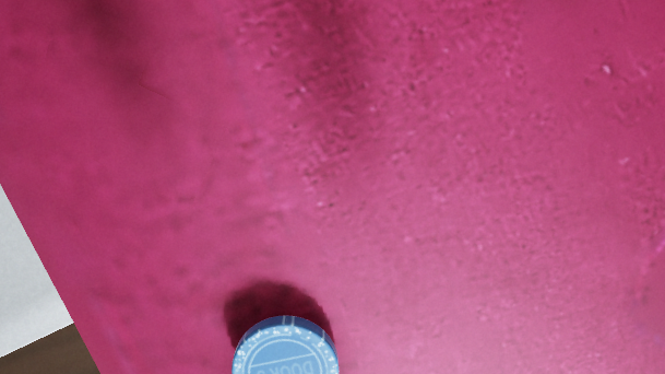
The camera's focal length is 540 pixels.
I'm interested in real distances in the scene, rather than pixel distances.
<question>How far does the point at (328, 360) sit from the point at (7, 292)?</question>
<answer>Straight line: 37 cm.</answer>
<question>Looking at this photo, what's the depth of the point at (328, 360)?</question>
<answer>The depth is 14 cm.</answer>
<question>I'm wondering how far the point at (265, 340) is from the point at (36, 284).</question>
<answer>About 35 cm.</answer>
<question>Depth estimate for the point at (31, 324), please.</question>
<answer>Maybe 42 cm.</answer>
